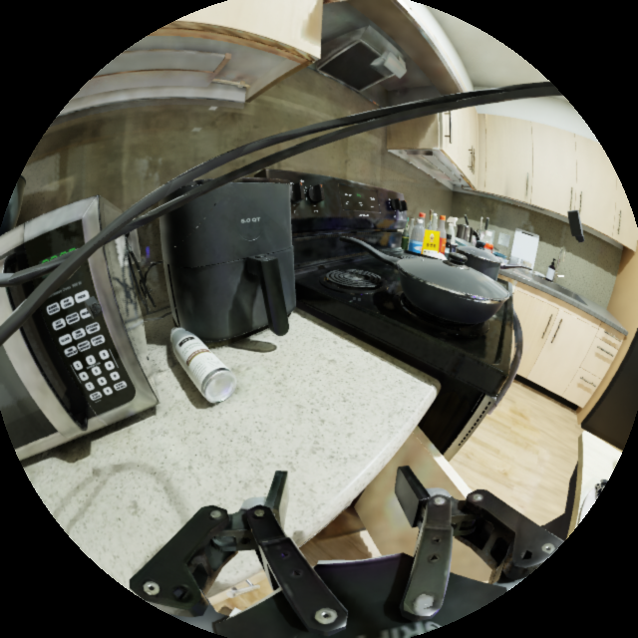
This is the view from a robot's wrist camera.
Please estimate how far the white oil spray can seen at (207, 376) lies from the cabinet door seen at (566, 331). A rough figure will do.
Around 208 cm
Please estimate how far the spot at (175, 187) lies from the spot at (261, 146). A rough figure will do.
Around 4 cm
Please estimate how far the fryer basket seen at (256, 297) lies from the spot at (205, 371). A rough figure will do.
Around 18 cm
Please estimate how far the black pan seen at (464, 313) lies from the spot at (447, 478). A rough figure will do.
Around 29 cm
Please estimate how far the spot at (245, 561) lies from the spot at (467, 347). A rough figure will do.
Around 42 cm
Can you tell me which is farther away, the white oil spray can seen at (207, 376) or the spot at (467, 347)?
The spot at (467, 347)
The cabinet door seen at (566, 331) and the fryer basket seen at (256, 297): which is further from the camera?
The cabinet door
Tell me how far into the scene the black pan seen at (464, 313) sits, measured from the camera. A rough figure will do.
Around 35 cm
